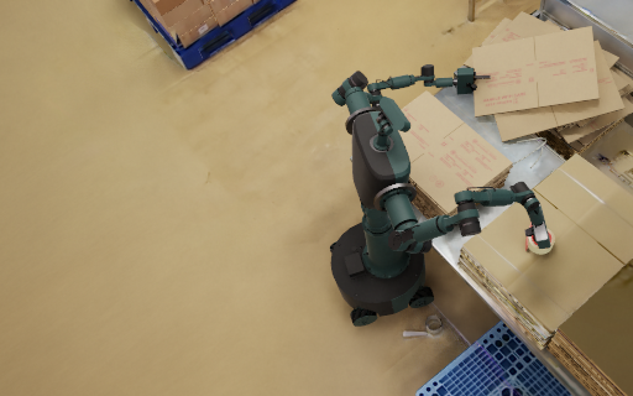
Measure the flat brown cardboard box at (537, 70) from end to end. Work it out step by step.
True size ≈ 52.8 cm
Edge pixels: (476, 80), (595, 62)
Size in the image = √((595 - 476)² + (80 - 62)²) = 120 px
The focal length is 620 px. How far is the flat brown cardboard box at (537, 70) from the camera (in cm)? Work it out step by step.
Depth = focal length × true size / size in the image = 620 × 52.8 / 120 = 272.8 cm
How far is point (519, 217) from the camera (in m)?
2.53
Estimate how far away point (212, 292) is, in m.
3.61
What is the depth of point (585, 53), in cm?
279.2
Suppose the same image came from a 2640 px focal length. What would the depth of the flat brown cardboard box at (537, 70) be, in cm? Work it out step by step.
Depth = focal length × true size / size in the image = 2640 × 52.8 / 120 = 1161.6 cm
